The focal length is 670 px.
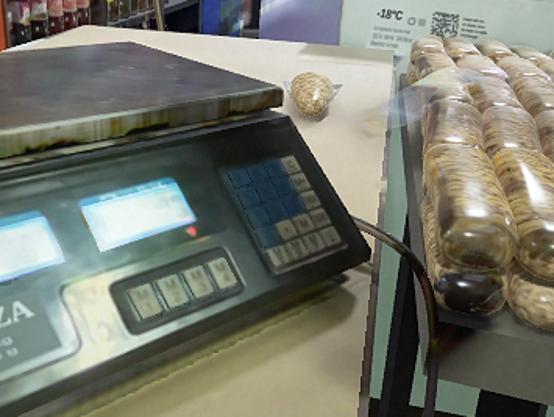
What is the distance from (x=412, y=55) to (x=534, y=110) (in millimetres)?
306

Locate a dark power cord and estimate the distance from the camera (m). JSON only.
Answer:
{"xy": [414, 263], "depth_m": 0.391}

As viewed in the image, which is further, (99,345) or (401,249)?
(401,249)

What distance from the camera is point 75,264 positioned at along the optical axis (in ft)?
0.954

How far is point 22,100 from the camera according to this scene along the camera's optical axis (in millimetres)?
338

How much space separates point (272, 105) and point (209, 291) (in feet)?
0.446

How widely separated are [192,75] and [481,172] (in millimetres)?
202

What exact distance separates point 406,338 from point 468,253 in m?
0.814

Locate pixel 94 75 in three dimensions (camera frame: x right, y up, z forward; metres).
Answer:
(-0.111, 0.080, 0.399)

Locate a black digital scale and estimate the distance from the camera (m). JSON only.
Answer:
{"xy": [139, 235], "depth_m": 0.313}

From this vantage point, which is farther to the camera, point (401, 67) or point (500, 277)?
point (401, 67)

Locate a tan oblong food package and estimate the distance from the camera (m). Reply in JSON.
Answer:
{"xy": [470, 189], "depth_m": 0.420}

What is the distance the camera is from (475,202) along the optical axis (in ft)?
1.322

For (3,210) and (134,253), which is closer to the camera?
(3,210)

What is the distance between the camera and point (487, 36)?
3.416 ft

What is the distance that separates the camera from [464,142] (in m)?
0.532

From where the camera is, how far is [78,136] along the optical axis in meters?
0.320

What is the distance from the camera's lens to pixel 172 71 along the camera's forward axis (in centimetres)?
42.4

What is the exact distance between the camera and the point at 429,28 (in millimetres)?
1053

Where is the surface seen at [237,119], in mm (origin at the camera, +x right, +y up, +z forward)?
(-23, 53, 395)
